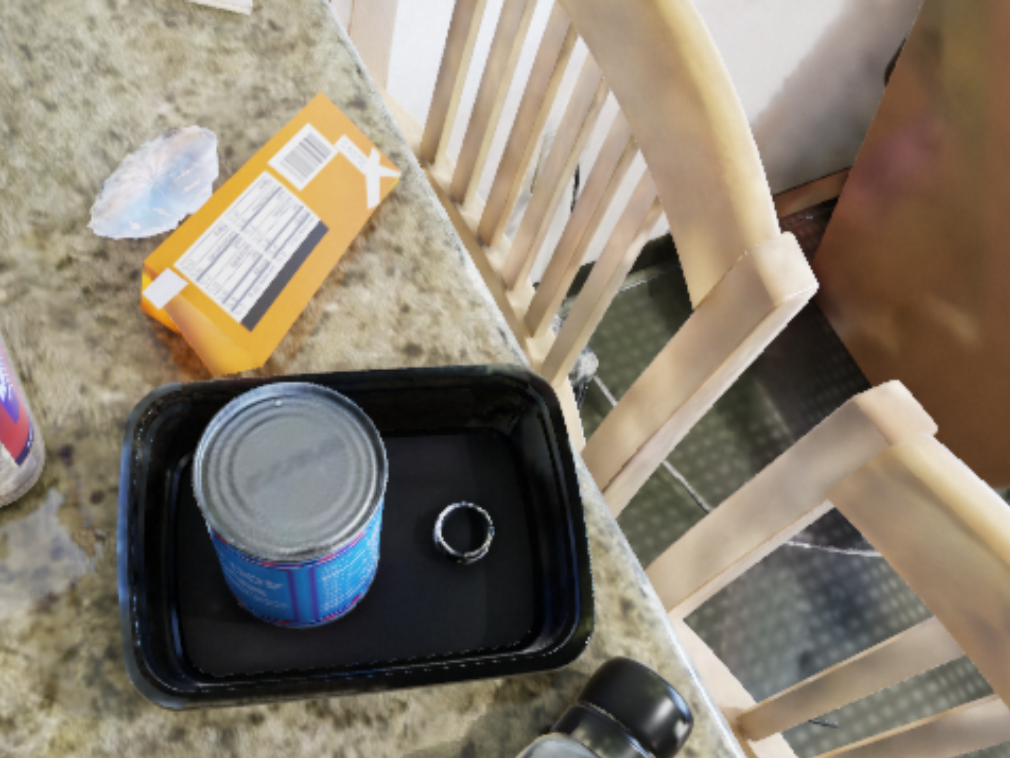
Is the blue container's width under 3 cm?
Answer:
no
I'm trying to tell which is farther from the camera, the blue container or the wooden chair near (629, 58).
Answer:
the wooden chair
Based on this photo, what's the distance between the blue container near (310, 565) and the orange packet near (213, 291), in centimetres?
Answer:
approx. 18.0 cm
